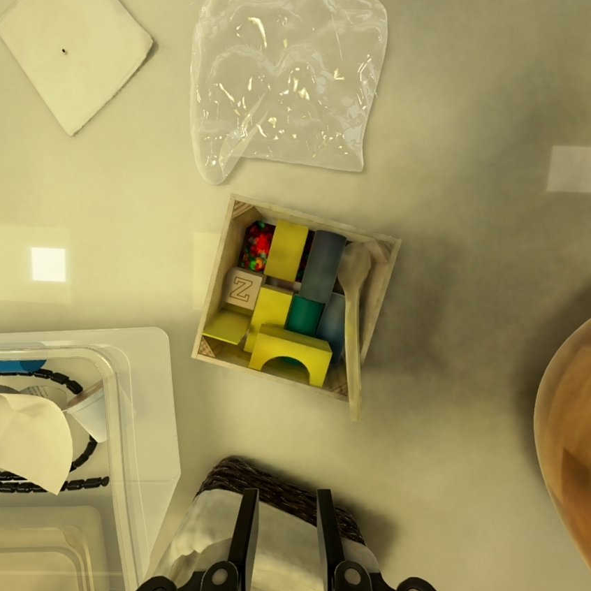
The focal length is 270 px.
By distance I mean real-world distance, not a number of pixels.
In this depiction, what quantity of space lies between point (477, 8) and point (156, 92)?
0.989 ft

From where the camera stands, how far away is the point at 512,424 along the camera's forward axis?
0.923 ft

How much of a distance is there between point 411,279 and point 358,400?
5.18 inches

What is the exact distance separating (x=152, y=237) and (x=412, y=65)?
0.29 meters

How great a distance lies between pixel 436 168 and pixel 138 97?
0.958 ft

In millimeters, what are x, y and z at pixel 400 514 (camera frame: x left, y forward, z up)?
(-111, 297, -231)

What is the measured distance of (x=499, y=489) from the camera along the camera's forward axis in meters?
0.29

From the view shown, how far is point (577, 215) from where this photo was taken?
25.3cm

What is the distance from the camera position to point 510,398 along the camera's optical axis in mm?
278

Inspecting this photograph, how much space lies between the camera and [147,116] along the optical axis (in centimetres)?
24.6

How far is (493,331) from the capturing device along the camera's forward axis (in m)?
0.27

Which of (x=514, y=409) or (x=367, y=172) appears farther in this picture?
(x=514, y=409)

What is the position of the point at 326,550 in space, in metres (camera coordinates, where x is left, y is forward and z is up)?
(-0.011, 0.105, -0.095)

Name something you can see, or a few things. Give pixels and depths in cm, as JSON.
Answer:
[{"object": "clear plastic bag", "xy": [250, 98], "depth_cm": 21.4}, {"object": "yellow bridge", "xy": [276, 341], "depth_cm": 20.9}, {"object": "dark cylinder", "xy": [331, 246], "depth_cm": 22.4}, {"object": "beige spoon", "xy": [355, 253], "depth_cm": 25.0}, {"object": "yellow toy block", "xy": [273, 296], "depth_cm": 23.4}]

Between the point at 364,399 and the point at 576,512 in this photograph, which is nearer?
the point at 576,512

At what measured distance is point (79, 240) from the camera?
26.3 centimetres

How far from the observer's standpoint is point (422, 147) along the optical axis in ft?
0.81

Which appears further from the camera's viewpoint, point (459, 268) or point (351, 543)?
point (459, 268)
